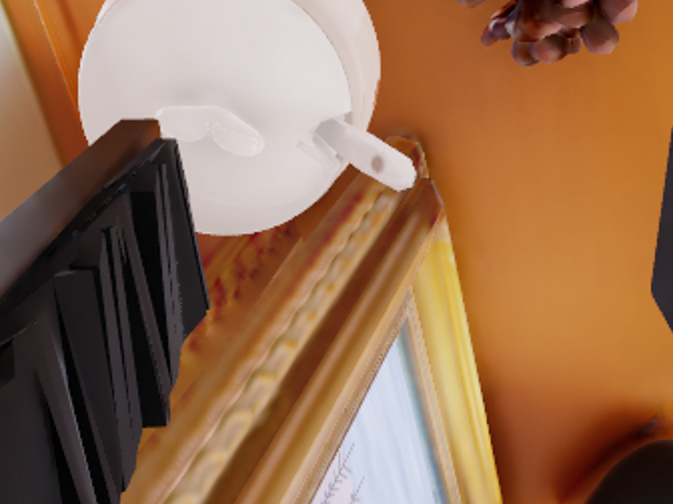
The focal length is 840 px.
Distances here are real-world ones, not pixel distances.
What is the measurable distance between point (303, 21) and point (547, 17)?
7.4 cm

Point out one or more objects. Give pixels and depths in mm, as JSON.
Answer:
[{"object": "white spoon", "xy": [377, 163], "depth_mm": 220}]

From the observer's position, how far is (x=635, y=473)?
0.350m

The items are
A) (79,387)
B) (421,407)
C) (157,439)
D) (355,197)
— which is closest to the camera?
(79,387)

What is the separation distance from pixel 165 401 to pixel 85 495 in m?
0.018

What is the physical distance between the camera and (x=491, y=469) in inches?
13.88

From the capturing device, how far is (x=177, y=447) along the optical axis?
0.588 feet

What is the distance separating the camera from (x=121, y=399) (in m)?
0.064

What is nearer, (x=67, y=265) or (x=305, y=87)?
(x=67, y=265)

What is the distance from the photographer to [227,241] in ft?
0.920

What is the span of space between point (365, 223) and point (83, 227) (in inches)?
7.97

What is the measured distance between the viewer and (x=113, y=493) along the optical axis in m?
0.062

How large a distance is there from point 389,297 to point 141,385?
0.599 feet

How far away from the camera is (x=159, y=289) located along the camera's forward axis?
0.239 feet

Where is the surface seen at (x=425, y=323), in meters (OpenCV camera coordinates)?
(0.033, 0.026, 0.307)

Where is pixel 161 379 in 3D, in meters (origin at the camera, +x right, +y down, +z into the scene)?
(-0.015, 0.011, 0.073)

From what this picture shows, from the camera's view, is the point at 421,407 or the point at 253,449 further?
the point at 421,407

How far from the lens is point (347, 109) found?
0.231 meters
